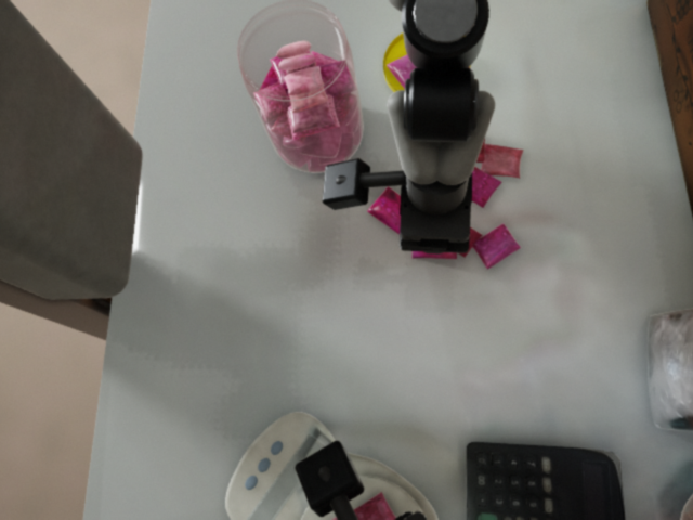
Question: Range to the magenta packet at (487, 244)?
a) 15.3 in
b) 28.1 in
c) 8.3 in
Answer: b) 28.1 in

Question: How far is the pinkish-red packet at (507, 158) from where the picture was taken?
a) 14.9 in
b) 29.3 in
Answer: b) 29.3 in

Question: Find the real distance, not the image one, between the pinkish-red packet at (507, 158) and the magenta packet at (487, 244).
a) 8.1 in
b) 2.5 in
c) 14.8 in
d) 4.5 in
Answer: d) 4.5 in

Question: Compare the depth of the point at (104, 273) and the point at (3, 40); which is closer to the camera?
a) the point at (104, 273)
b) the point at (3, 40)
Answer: b) the point at (3, 40)

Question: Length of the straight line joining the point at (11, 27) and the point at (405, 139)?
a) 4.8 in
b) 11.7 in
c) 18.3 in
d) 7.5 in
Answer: b) 11.7 in

